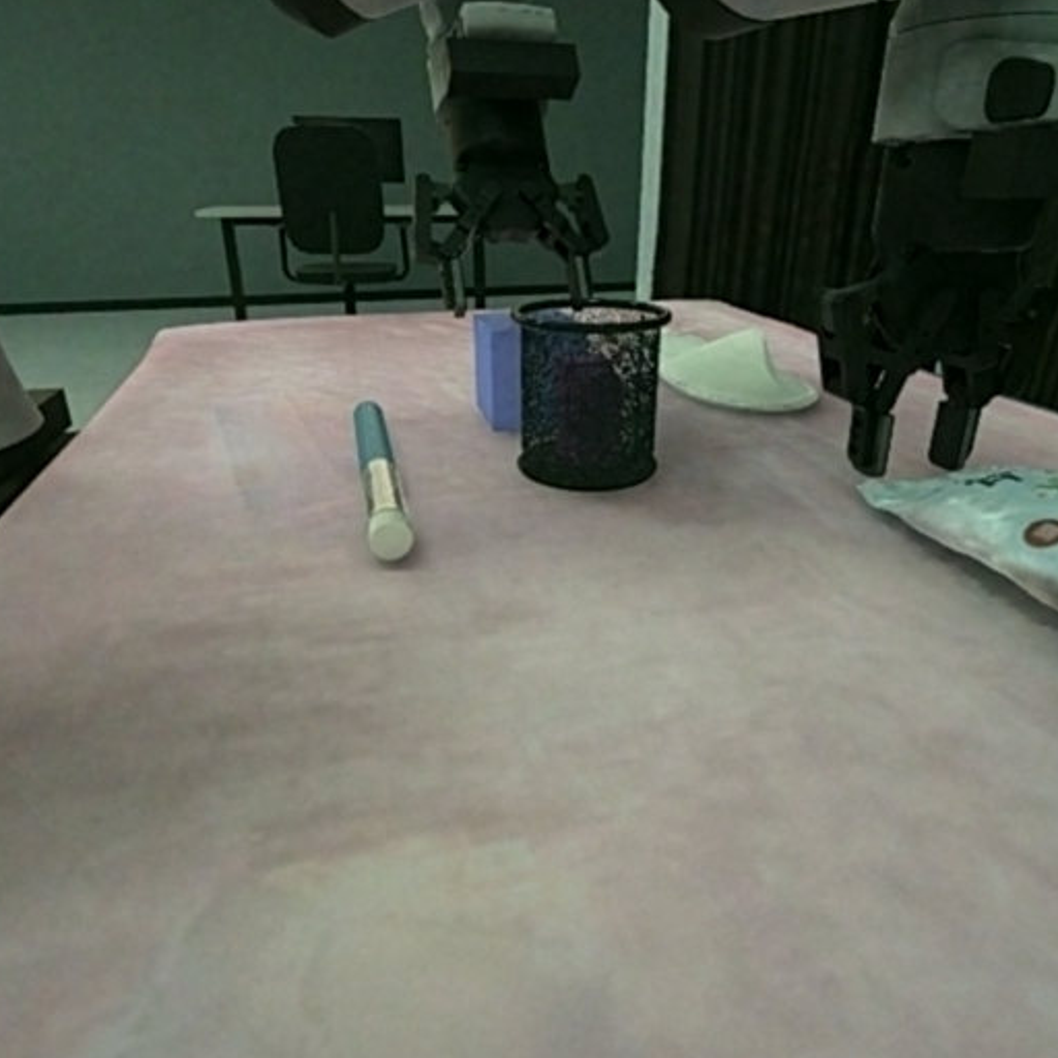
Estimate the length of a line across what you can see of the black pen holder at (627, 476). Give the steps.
True span ≈ 7.7 cm
Edges: (521, 394), (657, 394)
Apparent span = 657 - 521 = 136 px
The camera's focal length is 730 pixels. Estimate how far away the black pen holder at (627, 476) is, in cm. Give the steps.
Distance from the camera = focal length × true span / apparent span = 730 × 7.7 / 136 = 41.3 cm
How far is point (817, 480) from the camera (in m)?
0.43
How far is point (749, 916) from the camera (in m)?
0.17
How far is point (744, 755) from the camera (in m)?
0.22
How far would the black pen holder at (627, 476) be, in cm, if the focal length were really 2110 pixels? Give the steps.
Distance from the camera = focal length × true span / apparent span = 2110 × 7.7 / 136 = 119.5 cm
